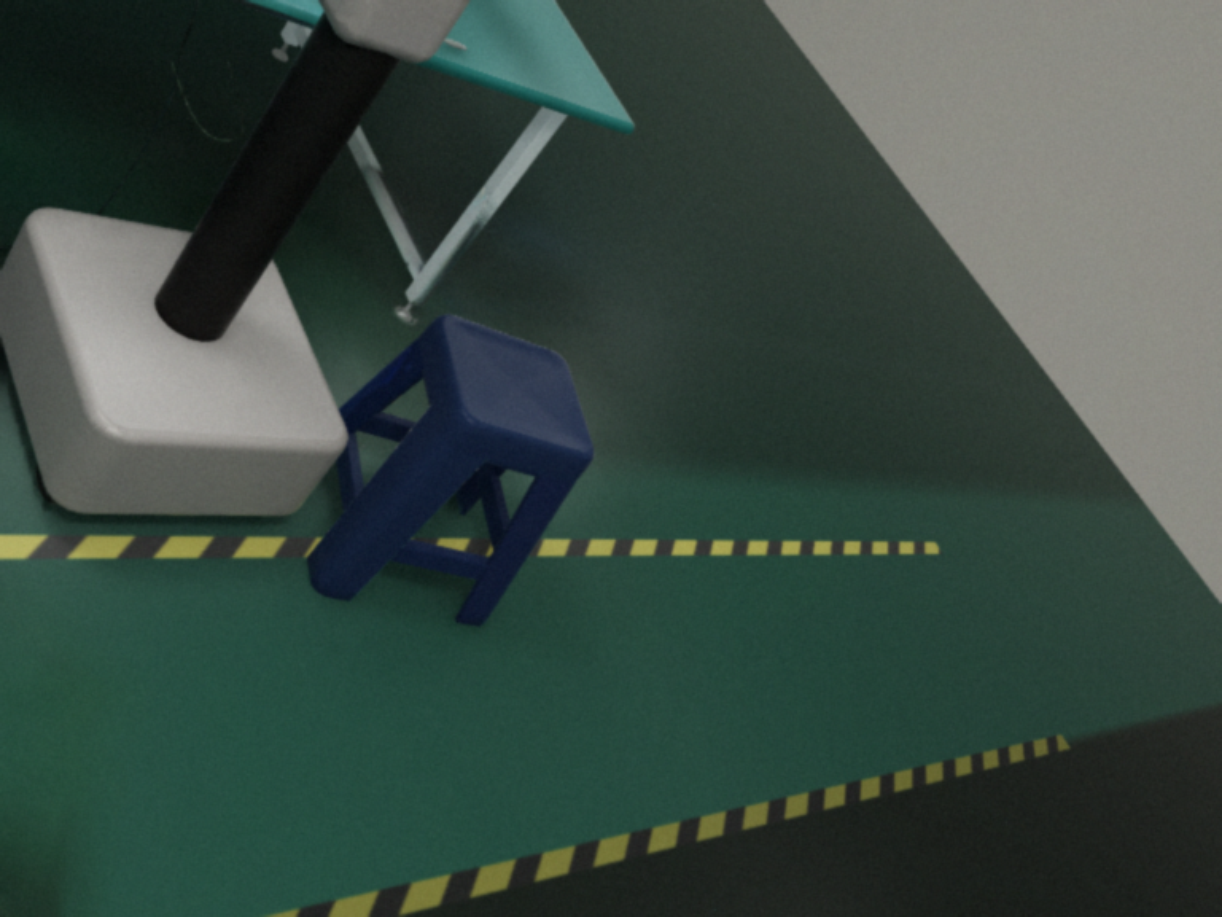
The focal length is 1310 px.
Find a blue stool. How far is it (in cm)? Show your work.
Pixel: (463, 446)
Endpoints: (436, 571), (489, 328)
Span in the image = √((489 − 436)² + (571 − 328)²) = 249 px
Actual span ≈ 46.6 cm
Distance = focal length × actual span / span in the image = 1310 × 46.6 / 249 = 245.2 cm
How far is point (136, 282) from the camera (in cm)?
225.4
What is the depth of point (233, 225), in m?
2.105
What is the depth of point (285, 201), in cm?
208.0
